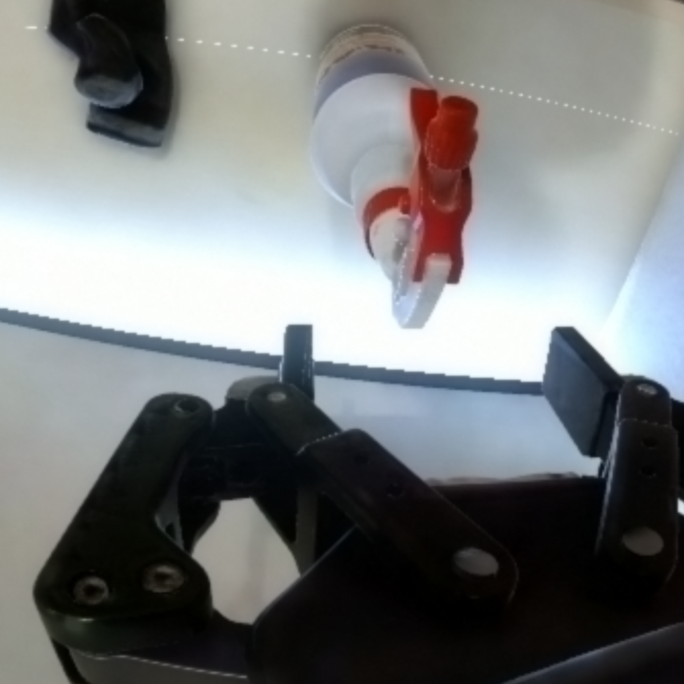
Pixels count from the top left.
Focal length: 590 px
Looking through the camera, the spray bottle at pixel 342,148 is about 30 cm away.
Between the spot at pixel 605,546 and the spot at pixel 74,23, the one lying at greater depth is the spot at pixel 74,23.
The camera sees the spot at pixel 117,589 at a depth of 7 cm.
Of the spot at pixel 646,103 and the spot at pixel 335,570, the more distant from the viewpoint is the spot at pixel 646,103.
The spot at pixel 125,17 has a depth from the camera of 37 cm.
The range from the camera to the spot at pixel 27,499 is 43 cm.
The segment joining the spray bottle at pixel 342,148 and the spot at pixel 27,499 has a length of 37 cm.
